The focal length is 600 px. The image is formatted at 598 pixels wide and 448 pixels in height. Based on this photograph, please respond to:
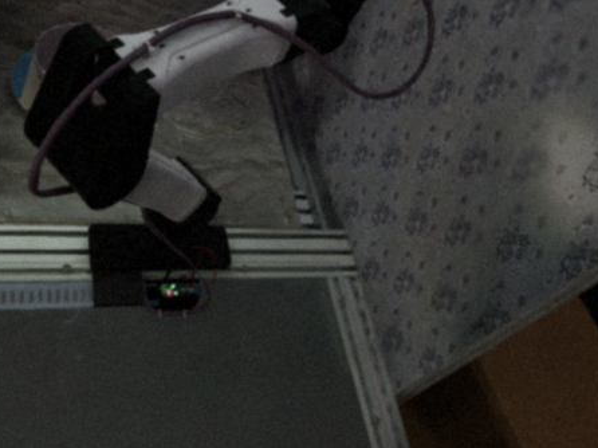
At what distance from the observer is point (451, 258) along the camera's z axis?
0.766m

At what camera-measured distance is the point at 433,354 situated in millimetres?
788

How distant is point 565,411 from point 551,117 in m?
0.543

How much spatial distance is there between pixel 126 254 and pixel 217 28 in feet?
1.287

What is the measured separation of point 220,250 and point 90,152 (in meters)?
0.414

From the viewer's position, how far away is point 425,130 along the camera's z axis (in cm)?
82.2

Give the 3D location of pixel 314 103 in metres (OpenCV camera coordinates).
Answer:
(0.021, -0.221, 1.120)

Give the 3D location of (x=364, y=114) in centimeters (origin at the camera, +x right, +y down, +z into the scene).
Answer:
(9.6, -17.2, 96.4)

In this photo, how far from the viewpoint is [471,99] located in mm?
745

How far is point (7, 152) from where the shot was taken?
2.760ft

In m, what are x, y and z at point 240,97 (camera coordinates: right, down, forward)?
(-0.112, -0.230, 1.089)

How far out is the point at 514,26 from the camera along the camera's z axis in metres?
0.688

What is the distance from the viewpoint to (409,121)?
856 mm

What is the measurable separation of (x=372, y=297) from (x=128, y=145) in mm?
547

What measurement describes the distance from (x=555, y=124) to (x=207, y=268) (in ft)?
1.550

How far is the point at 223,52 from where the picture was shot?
1.691 ft

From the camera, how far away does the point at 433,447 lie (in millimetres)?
1074
